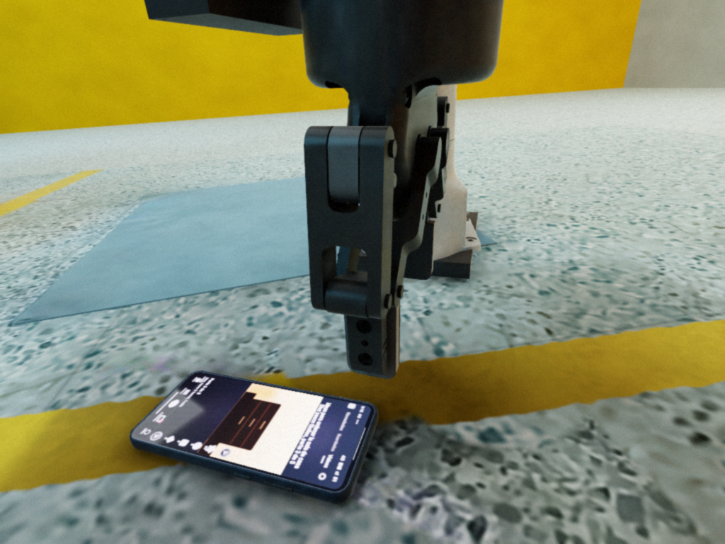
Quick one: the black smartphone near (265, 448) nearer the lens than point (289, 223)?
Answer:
Yes
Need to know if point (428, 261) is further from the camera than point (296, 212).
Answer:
No
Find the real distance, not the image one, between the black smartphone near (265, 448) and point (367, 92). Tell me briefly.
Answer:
Measured point to point, the black smartphone near (265, 448) and point (367, 92) are 230 millimetres apart.
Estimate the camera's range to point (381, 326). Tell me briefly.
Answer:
In camera coordinates, point (381, 326) has a depth of 147 millimetres.
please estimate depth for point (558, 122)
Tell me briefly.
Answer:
Point (558, 122) lies at roughly 1828 millimetres from the camera.
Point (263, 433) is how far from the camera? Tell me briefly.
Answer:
Point (263, 433) lies at roughly 271 millimetres from the camera.
